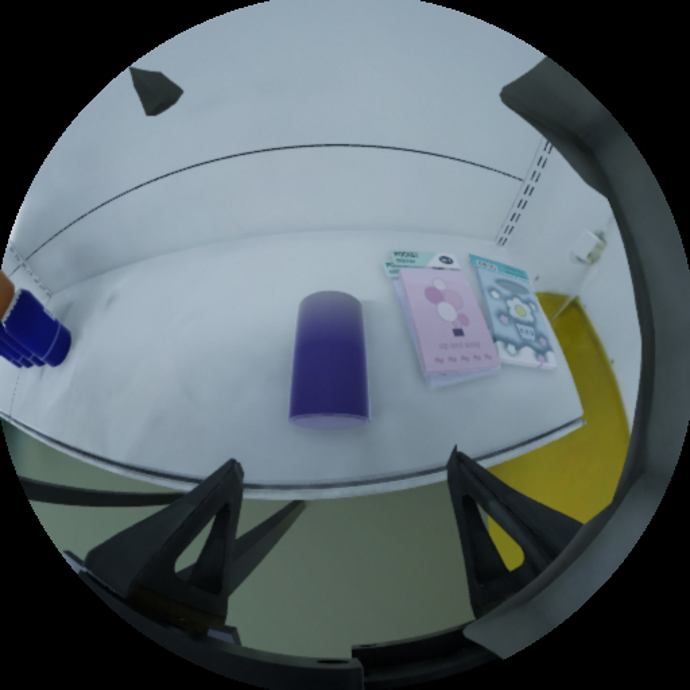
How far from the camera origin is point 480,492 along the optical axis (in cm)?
6.5

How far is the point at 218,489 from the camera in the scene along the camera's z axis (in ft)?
0.224

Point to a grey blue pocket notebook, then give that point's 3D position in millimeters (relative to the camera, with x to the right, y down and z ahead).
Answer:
(523, 344), at (181, -1, 200)

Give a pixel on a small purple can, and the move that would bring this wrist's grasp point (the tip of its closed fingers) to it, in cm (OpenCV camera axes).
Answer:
(328, 342), offset (-1.1, -5.4, 5.3)

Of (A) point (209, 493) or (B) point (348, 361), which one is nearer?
(A) point (209, 493)

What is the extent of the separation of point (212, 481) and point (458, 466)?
0.314 ft

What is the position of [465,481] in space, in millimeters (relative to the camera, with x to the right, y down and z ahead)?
(47, 53, 76)

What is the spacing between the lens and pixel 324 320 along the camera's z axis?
154mm

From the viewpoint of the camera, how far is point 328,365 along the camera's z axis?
138 millimetres

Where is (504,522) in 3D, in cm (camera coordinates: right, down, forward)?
(4.9, 5.4, 4.9)

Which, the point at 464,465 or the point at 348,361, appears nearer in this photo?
the point at 464,465

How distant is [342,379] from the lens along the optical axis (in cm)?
13.6

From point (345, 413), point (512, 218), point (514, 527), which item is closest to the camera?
point (514, 527)

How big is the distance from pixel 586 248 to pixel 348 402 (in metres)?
0.685

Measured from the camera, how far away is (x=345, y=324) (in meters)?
0.155

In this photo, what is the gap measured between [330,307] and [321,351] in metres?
0.032

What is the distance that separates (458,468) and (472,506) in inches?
0.75

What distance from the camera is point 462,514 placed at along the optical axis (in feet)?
0.242

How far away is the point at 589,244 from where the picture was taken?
33.6cm
